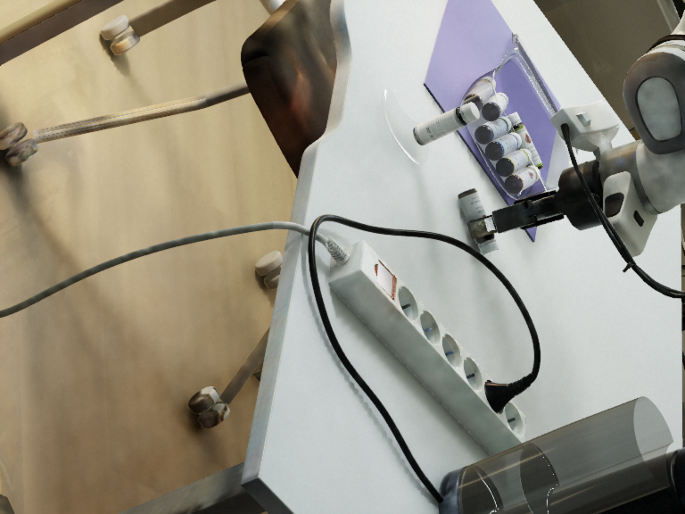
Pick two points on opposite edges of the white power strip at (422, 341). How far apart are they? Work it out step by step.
Real size ~ 5.9 cm
Opposite edges: (402, 361), (441, 324)
Size in the image = sqrt((441 - 402)**2 + (361 - 324)**2) = 54 px
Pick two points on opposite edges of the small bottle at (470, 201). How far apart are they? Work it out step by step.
Real size ~ 3.5 cm
Opposite edges: (466, 191), (477, 218)
Size in the image = sqrt((477 - 466)**2 + (218 - 191)**2) = 29 px
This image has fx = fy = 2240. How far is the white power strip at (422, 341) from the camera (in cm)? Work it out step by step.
Depth = focal length * real size / size in the image = 2240 * 5.9 / 54 = 244.7 cm
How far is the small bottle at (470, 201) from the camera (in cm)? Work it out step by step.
Depth = focal length * real size / size in the image = 2240 * 3.5 / 29 = 270.3 cm
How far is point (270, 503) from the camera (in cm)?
205.4
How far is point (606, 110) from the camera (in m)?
2.599
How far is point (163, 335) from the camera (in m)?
3.410
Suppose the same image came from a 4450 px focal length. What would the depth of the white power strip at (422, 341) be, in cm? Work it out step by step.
Depth = focal length * real size / size in the image = 4450 * 5.9 / 54 = 486.2 cm
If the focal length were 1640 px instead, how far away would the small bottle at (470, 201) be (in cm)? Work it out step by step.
Depth = focal length * real size / size in the image = 1640 * 3.5 / 29 = 197.9 cm
